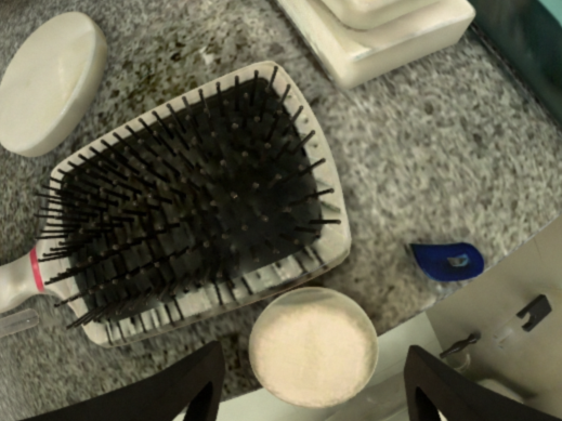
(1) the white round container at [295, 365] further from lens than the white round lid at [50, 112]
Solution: no
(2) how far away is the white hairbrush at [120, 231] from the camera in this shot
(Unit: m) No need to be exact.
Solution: 0.10
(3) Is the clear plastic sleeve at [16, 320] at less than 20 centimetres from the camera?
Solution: yes
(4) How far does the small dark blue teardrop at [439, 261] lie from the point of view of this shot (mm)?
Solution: 105
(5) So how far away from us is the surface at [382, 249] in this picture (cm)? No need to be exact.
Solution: 11
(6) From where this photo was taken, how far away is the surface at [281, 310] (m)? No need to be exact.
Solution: 0.10
